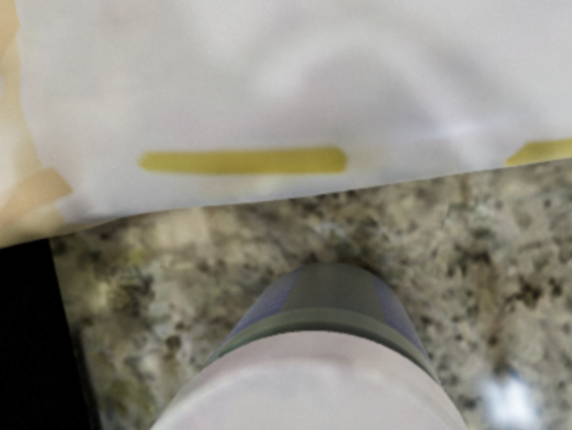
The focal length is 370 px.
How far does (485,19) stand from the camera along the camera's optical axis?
74 mm

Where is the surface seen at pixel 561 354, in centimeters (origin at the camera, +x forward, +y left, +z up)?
(13.0, -10.9, -5.4)

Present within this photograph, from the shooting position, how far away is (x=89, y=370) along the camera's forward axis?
0.17 meters

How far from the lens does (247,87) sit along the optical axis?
0.09 m

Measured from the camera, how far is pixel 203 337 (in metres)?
0.16

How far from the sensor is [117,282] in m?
0.16

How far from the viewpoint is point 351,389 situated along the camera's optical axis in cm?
6.1

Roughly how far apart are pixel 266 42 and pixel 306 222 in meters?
0.07

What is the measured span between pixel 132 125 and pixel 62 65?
0.02 metres

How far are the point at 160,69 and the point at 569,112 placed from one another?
97 mm

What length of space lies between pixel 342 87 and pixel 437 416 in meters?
0.07

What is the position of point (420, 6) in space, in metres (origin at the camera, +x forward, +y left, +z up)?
(0.076, -0.031, 0.048)

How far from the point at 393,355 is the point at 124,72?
0.271 feet

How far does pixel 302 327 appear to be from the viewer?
0.08 meters

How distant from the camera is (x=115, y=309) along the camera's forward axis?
0.16m

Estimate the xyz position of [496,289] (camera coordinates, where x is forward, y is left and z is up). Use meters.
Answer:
(0.133, -0.084, -0.029)

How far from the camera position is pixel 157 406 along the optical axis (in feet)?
0.53
